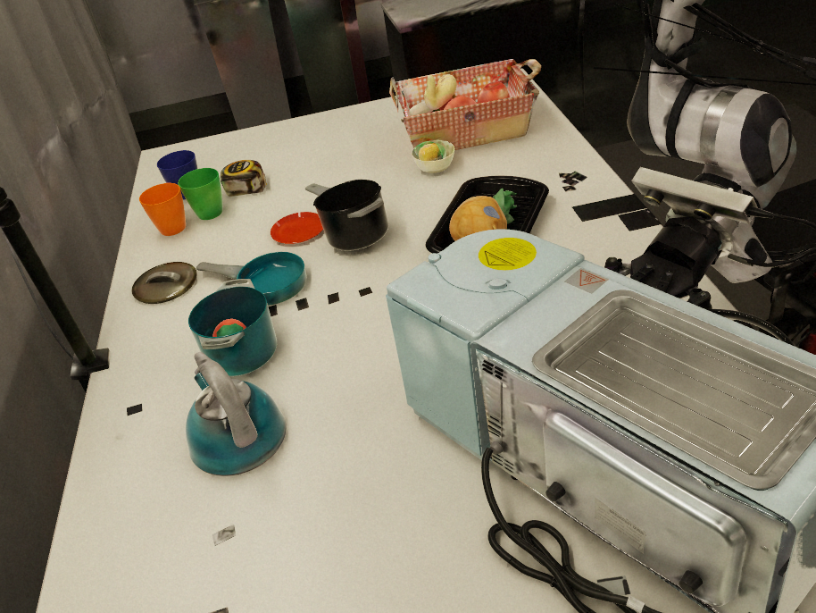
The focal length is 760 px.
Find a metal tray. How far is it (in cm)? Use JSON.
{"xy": [671, 385], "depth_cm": 68.1}
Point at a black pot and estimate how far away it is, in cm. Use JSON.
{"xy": [348, 210], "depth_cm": 122.1}
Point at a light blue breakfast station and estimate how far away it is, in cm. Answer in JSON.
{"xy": [441, 338], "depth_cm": 80.3}
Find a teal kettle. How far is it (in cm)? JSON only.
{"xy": [263, 423], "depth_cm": 93.8}
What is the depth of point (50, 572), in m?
0.87
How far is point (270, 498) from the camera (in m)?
0.90
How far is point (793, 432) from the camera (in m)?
0.62
